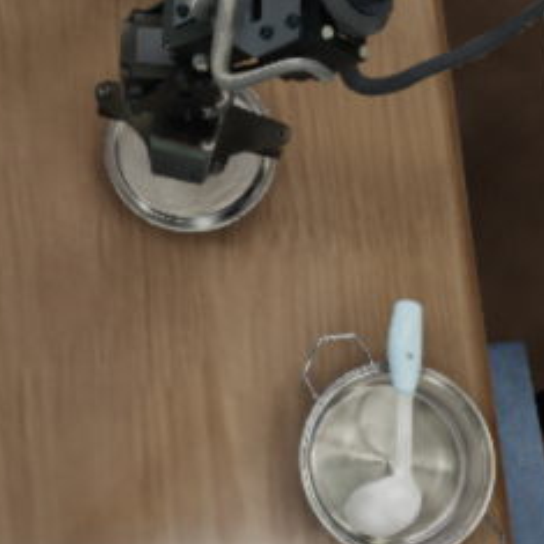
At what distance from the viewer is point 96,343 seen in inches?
24.14

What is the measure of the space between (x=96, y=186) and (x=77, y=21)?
0.10m

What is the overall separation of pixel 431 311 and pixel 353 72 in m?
0.23

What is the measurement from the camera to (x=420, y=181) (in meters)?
0.65

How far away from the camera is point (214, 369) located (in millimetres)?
616

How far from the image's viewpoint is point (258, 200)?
0.62 metres

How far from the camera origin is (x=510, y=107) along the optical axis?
1.40m

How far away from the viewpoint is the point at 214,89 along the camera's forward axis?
1.525 feet

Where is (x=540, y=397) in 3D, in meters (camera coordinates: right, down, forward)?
(0.226, 0.104, 0.951)

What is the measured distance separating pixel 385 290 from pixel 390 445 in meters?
0.09

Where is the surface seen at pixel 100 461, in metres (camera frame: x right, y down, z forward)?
(-0.093, 0.102, 0.600)

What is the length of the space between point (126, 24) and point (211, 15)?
0.234 ft

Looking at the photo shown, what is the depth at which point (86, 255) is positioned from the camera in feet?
2.04

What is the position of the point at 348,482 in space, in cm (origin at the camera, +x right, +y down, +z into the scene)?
(4.1, 11.3, 60.9)

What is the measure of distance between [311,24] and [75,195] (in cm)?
27.4

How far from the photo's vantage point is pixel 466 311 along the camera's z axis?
63.6 cm

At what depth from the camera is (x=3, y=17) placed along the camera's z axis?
648 mm
